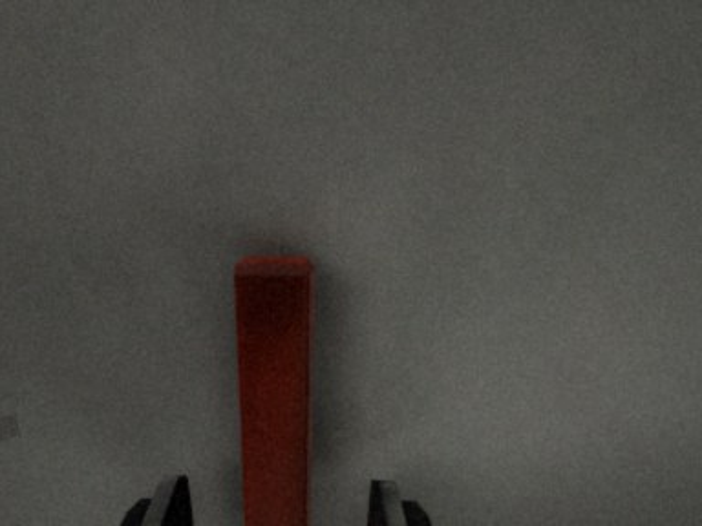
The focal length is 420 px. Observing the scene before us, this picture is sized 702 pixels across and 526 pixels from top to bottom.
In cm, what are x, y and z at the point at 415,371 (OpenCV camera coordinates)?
(1.8, 3.2, 12.6)

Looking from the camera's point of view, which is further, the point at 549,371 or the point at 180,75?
the point at 549,371

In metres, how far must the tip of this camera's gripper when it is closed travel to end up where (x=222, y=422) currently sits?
0.026

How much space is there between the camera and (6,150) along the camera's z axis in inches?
3.84

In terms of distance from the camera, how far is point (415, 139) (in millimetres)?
107

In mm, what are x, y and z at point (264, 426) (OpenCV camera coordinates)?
(-23, 42, 106)

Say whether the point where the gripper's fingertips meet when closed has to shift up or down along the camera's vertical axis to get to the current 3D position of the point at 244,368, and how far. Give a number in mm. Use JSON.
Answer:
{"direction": "up", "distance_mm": 40}

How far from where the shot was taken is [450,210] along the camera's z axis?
0.113m

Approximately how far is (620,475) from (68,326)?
0.174 meters

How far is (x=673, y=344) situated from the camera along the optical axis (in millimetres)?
131

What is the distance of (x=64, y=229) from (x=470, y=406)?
0.411ft

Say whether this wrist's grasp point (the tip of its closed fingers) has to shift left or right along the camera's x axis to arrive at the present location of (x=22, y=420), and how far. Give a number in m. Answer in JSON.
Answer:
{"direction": "left", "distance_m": 0.079}

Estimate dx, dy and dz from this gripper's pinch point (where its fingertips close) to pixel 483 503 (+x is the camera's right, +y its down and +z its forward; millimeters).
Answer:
(63, 12, 22)

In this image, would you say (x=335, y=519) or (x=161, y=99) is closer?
(x=161, y=99)

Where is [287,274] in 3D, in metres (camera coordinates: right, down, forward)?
(-0.015, 0.003, 0.096)

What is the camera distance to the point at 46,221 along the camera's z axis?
10.3 centimetres

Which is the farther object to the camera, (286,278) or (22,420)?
(22,420)

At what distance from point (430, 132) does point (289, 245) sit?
0.149ft

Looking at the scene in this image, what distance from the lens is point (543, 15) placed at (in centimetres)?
10.2

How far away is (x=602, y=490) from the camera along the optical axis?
0.472 ft

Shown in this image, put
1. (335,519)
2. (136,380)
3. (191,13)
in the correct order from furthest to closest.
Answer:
1. (335,519)
2. (136,380)
3. (191,13)

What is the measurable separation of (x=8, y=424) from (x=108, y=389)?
0.113ft

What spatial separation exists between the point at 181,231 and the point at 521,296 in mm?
94

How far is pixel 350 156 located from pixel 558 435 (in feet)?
0.348

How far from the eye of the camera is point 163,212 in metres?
0.106

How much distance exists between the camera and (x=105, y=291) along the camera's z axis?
11.0 centimetres

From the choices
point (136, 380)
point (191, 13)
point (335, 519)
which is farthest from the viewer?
point (335, 519)
